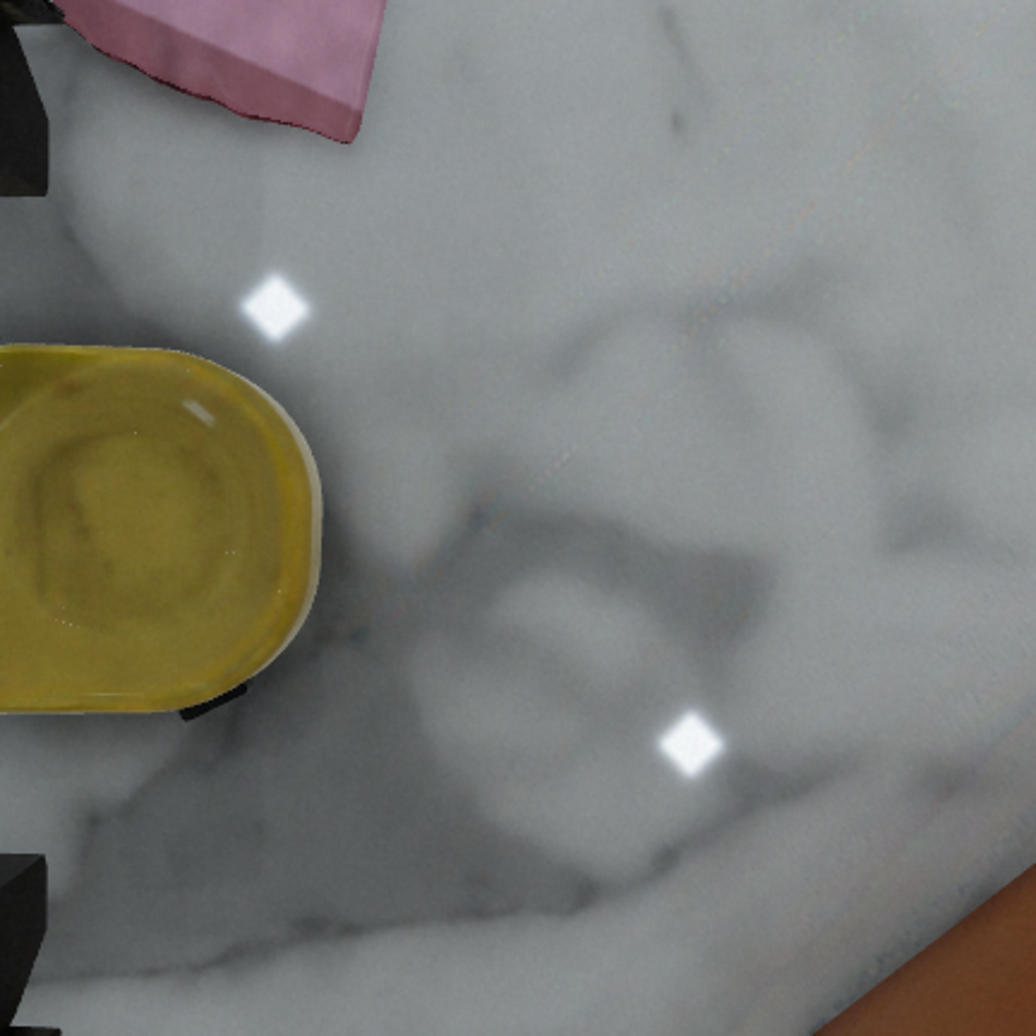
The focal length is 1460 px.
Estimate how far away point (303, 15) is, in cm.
22.0
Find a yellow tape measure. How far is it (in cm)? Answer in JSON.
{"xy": [109, 492], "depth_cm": 20.1}
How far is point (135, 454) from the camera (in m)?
0.202
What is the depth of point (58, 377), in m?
0.200
